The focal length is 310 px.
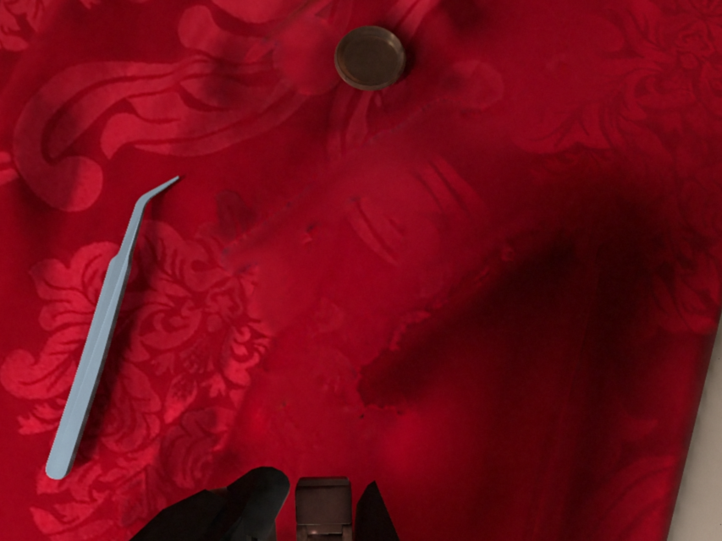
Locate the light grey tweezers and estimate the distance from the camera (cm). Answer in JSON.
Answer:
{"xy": [73, 432], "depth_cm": 12.9}

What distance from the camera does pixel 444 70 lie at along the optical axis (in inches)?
5.85

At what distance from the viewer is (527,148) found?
147 millimetres

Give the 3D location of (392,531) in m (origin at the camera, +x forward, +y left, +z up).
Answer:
(0.071, -0.007, -0.060)

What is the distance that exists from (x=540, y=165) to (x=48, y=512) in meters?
0.27

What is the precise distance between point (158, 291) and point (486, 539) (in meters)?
0.18

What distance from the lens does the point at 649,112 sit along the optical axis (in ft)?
0.49

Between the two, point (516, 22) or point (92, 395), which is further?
point (516, 22)

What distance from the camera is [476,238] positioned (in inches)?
5.63

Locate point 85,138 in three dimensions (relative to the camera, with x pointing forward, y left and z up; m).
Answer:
(0.146, 0.134, 0.065)

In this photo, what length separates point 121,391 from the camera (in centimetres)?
13.5

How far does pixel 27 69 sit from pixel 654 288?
316 mm

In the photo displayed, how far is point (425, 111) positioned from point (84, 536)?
245 millimetres

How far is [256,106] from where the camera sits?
143 millimetres

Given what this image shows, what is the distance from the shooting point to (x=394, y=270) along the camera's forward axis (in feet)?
0.46

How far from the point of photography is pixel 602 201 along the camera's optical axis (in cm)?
14.6
